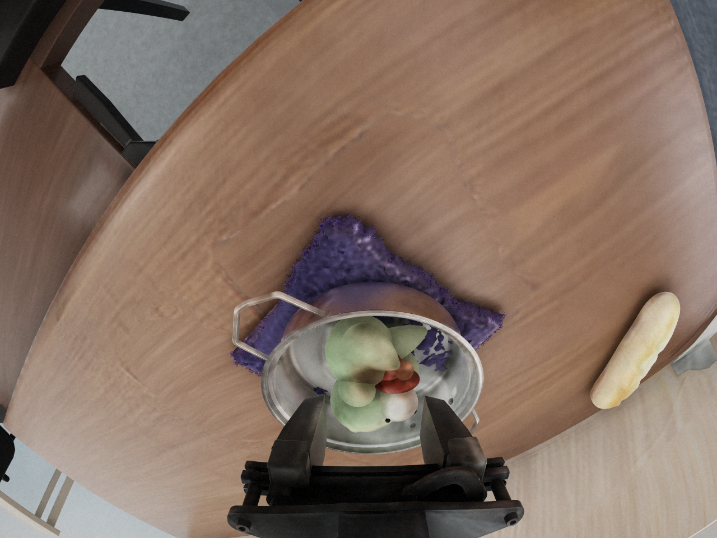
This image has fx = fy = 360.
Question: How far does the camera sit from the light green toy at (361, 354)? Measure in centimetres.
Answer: 13.9cm

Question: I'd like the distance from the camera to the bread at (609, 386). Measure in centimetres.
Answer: 20.0cm

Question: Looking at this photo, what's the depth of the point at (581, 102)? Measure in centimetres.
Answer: 12.9cm

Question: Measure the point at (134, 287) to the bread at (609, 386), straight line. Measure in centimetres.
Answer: 31.0cm

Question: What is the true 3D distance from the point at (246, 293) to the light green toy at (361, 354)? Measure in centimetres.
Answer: 7.5cm

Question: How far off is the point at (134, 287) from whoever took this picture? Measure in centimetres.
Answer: 18.0cm

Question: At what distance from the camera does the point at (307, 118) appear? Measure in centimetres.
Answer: 13.7cm

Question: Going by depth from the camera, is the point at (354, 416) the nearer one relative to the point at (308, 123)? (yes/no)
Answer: No

